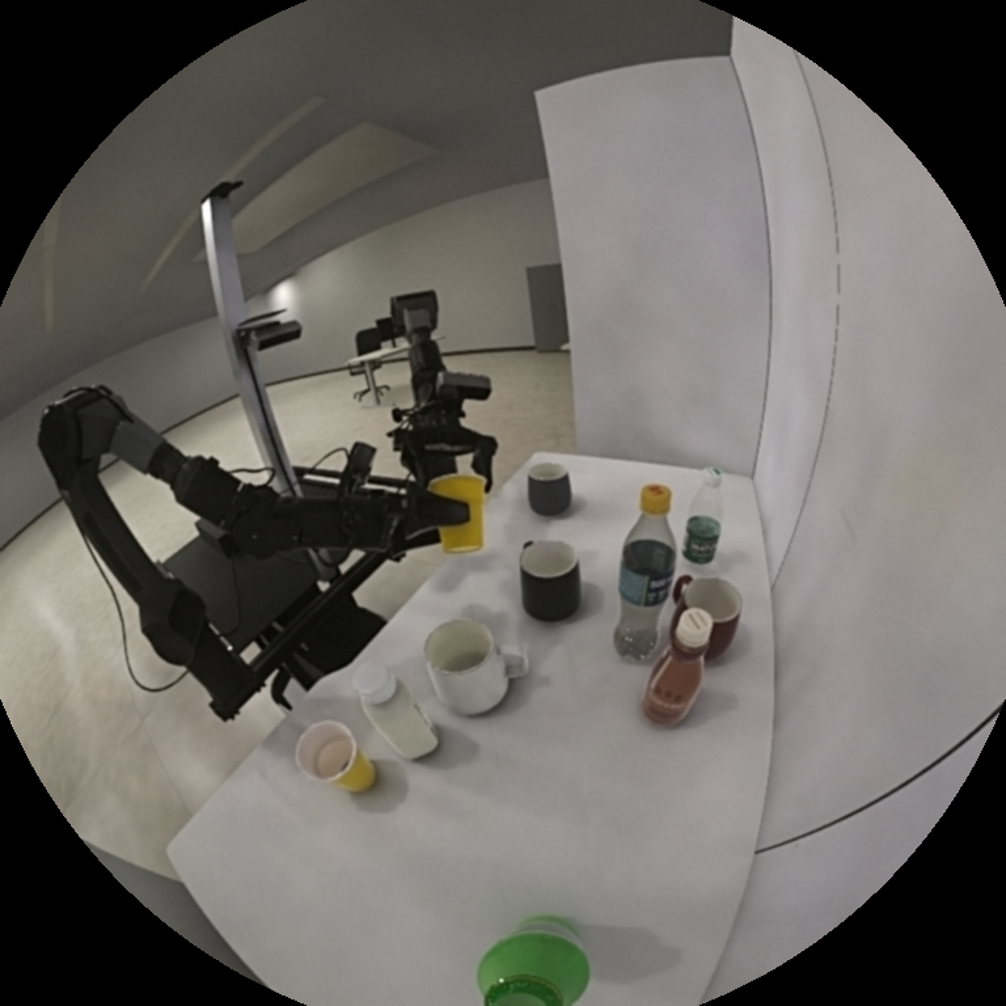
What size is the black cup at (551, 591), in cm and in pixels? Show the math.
Physical size ≈ 12.1 cm
Edge pixels: (551, 539), (551, 622)
Size in pixels = 622 - 539 = 83 px
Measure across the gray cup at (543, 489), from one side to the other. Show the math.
Physical size ≈ 8.5 cm
Edge pixels: (528, 489), (570, 489)
Size in pixels = 570 - 528 = 42 px
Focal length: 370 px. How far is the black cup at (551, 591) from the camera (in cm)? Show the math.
Depth = focal length × physical size / size in pixels = 370 × 12.1 / 83 = 53.9 cm
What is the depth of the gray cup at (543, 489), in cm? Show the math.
Depth = focal length × physical size / size in pixels = 370 × 8.5 / 42 = 74.9 cm
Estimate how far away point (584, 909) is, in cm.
18.6
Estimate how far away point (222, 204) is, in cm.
31.5
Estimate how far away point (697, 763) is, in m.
0.299
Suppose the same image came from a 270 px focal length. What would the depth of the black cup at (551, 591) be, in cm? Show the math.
Depth = focal length × physical size / size in pixels = 270 × 12.1 / 83 = 39.4 cm
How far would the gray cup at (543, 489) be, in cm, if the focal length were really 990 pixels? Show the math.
Depth = focal length × physical size / size in pixels = 990 × 8.5 / 42 = 200.4 cm
